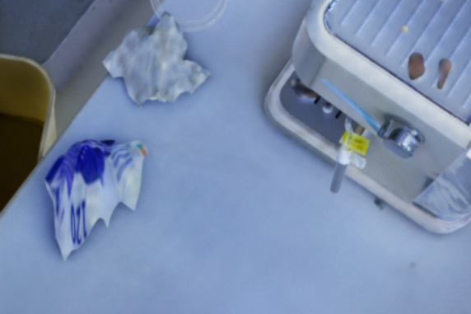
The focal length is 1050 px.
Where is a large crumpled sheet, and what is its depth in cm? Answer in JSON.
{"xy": [156, 68], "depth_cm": 114.6}
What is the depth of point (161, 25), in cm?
114.9
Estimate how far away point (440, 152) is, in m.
0.931
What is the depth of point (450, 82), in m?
0.898
